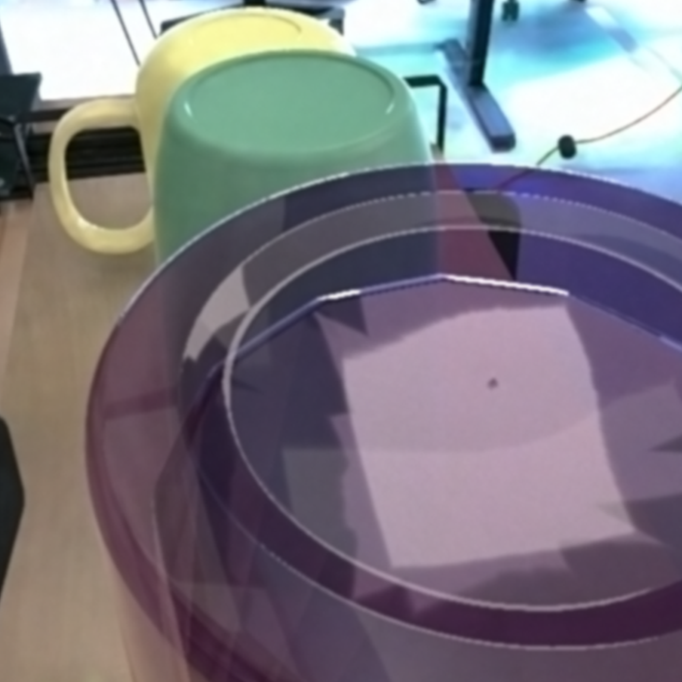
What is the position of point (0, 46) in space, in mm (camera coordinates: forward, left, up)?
(1408, 577, 498)

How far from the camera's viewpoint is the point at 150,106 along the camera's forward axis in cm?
27.6

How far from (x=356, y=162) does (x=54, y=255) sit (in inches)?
8.81

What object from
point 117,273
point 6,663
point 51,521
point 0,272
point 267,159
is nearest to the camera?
point 267,159

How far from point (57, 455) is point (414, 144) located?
160mm

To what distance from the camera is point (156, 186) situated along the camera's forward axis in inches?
6.98

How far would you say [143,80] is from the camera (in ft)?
0.919

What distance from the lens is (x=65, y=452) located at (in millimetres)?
262

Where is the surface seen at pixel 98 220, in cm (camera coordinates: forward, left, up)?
(36.7, 10.8, 5.4)

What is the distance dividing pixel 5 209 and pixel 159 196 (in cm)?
53.2

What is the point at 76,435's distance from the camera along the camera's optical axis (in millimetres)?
268

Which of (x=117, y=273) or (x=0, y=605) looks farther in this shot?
(x=117, y=273)

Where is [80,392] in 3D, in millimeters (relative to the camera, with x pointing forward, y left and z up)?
(284, 91, -18)

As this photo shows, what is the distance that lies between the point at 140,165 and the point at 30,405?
1.371 ft

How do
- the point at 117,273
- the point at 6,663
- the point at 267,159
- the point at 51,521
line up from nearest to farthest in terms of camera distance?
1. the point at 267,159
2. the point at 6,663
3. the point at 51,521
4. the point at 117,273

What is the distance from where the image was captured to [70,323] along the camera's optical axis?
0.312 m

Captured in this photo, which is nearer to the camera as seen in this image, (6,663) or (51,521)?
(6,663)

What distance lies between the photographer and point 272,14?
0.300 metres

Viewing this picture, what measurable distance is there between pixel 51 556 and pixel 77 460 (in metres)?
0.037

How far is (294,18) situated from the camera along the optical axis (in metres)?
0.297

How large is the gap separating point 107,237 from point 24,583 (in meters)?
0.149

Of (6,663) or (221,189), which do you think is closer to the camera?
(221,189)

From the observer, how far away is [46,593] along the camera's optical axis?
22.3 cm
